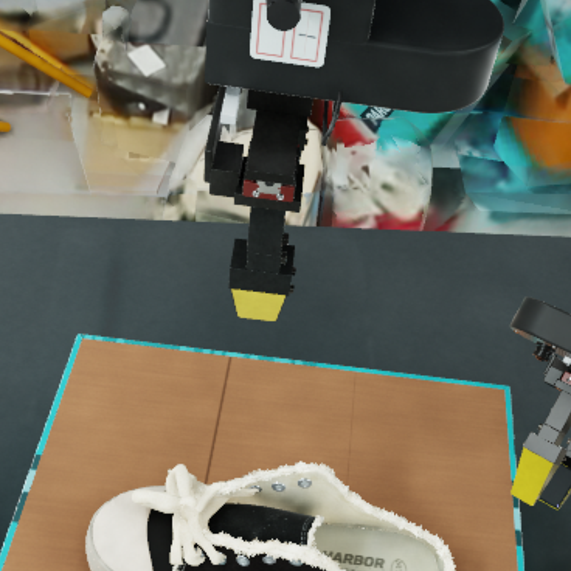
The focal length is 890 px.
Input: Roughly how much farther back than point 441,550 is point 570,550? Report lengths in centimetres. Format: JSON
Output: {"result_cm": 22.2}
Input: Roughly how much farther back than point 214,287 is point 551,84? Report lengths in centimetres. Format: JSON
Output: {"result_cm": 95.0}
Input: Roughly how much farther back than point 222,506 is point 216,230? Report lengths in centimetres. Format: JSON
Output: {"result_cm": 51.5}
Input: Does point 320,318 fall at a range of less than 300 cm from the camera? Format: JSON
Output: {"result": true}
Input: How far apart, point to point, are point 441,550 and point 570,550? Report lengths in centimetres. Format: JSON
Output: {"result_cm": 28.8}
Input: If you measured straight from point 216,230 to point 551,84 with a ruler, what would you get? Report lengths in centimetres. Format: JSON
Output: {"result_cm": 119.1}
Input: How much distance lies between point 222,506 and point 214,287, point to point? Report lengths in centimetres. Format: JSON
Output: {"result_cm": 47.2}
